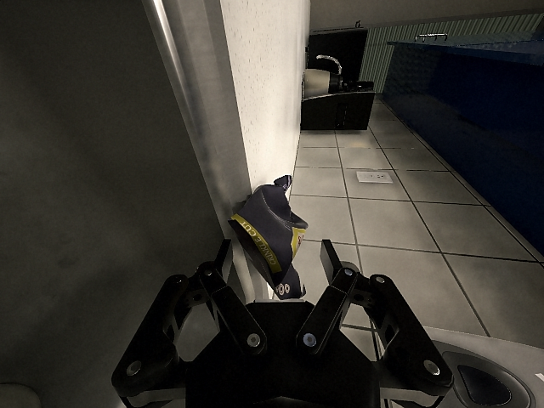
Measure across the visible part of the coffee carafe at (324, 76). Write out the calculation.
True size ≈ 20.1 cm
Edge pixels: (304, 76), (342, 76)
Apparent size = 342 − 304 = 38 px
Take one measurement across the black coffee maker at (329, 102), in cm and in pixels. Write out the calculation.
True size ≈ 35.6 cm
Edge pixels: (301, 101), (372, 104)
Apparent size = √((372 − 301)² + (104 − 101)²) = 71 px
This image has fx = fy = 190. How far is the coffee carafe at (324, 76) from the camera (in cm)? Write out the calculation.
Depth = focal length × true size ÷ apparent size = 190 × 20.1 ÷ 38 = 100.5 cm
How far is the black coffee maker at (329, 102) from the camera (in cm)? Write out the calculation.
Depth = focal length × true size ÷ apparent size = 190 × 35.6 ÷ 71 = 95.3 cm
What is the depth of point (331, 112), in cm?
101.7
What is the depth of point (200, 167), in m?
0.128
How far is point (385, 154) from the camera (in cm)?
88.3
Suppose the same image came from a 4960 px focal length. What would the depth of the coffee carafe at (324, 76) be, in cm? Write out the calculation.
Depth = focal length × true size ÷ apparent size = 4960 × 20.1 ÷ 38 = 2623.6 cm
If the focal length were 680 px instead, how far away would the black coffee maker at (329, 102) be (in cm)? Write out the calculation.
Depth = focal length × true size ÷ apparent size = 680 × 35.6 ÷ 71 = 341.0 cm
